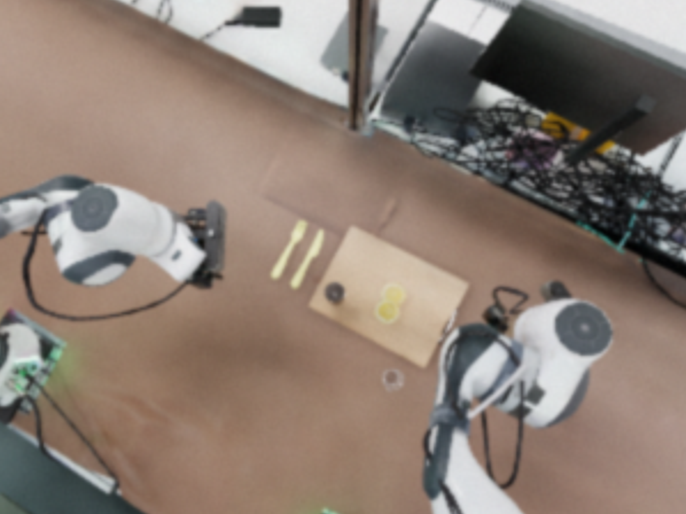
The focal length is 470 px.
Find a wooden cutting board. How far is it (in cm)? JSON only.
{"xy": [418, 329], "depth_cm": 116.4}
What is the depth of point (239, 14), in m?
1.318
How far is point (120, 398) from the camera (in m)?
1.258
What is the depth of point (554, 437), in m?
1.118
